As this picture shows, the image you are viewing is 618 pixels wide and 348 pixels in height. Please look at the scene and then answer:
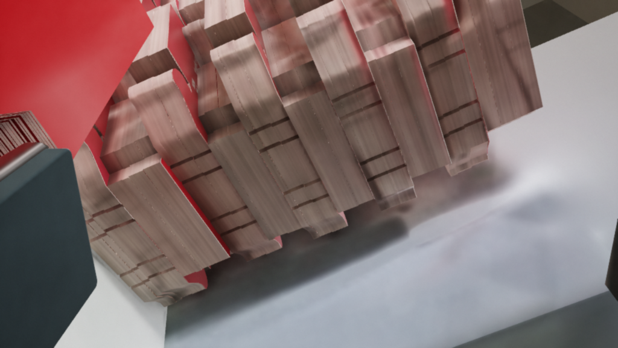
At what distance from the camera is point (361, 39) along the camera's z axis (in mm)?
521

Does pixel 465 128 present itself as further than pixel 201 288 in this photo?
No

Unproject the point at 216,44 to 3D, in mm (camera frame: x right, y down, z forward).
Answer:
(-89, -125, 560)

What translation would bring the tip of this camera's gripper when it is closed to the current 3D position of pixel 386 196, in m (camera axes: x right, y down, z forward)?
(0.078, 0.018, 0.538)

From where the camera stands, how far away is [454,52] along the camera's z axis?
0.537m

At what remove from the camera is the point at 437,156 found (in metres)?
0.586

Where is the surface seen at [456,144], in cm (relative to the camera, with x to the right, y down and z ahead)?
(15.1, -3.1, 59.2)

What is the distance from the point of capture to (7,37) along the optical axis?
154mm

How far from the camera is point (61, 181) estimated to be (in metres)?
0.074

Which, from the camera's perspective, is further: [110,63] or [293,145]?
[293,145]

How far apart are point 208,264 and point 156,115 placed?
18.2cm

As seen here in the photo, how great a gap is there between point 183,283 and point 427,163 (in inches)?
11.74

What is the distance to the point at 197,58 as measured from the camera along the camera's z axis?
65.5 centimetres

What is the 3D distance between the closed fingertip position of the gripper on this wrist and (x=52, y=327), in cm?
3.9

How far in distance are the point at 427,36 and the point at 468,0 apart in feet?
0.151

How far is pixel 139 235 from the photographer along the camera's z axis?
0.592 metres

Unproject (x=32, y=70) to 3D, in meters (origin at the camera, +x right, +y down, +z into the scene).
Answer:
(-0.076, -0.028, 0.159)

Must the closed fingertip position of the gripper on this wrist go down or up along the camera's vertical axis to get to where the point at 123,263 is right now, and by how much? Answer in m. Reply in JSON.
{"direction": "down", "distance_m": 0.088}

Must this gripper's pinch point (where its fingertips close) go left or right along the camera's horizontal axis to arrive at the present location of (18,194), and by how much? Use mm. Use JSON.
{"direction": "left", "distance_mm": 37}

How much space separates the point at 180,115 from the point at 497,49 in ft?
0.989

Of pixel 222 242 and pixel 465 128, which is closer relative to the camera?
pixel 465 128

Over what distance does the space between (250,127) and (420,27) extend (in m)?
0.180

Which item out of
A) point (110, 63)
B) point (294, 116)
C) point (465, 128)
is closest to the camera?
point (110, 63)

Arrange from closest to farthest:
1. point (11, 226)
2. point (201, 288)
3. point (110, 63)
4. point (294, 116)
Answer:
point (11, 226)
point (110, 63)
point (294, 116)
point (201, 288)

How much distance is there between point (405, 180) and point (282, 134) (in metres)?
0.143

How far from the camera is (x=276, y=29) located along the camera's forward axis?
605 millimetres

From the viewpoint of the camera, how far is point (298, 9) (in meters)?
0.535
